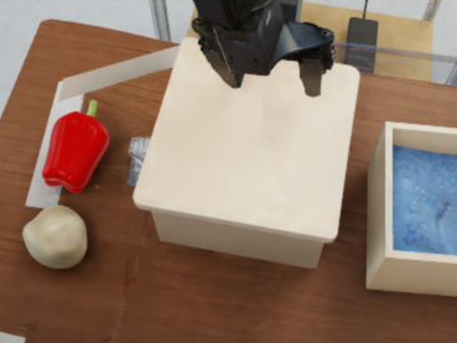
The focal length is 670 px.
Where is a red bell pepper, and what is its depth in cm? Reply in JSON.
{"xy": [72, 135], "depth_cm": 56.5}
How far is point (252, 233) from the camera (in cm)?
51.8
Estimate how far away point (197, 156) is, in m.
0.50
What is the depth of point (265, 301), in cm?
55.3
